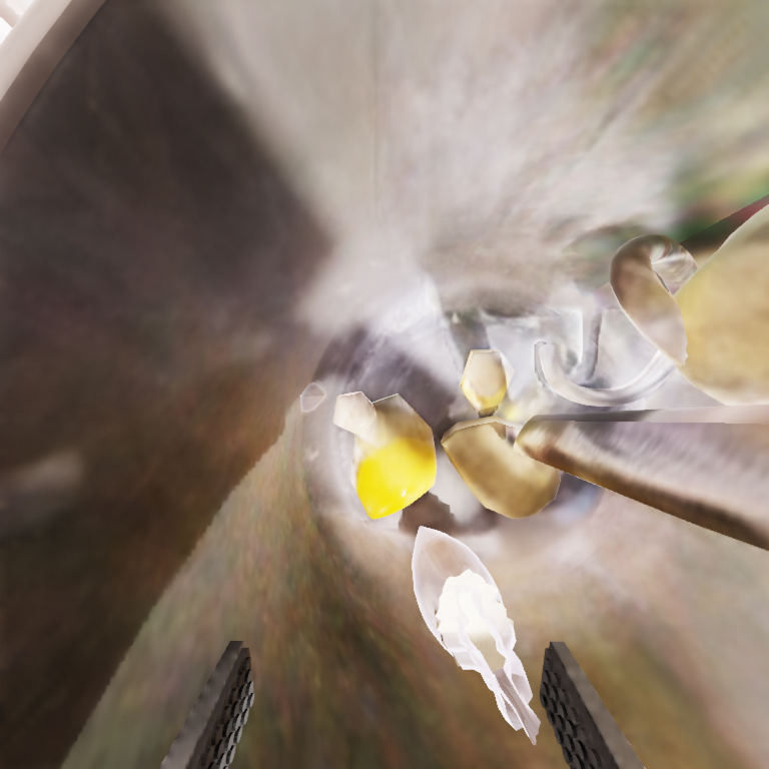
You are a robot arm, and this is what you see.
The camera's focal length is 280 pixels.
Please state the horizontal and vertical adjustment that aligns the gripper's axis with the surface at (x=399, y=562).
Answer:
Right 1.4 centimeters, down 16.6 centimeters
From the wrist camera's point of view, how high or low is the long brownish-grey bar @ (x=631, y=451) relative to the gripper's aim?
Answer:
Up 4.3 centimeters
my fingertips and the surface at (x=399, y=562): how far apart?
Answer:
~26.7 centimeters
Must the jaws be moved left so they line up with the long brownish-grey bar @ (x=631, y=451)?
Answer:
No
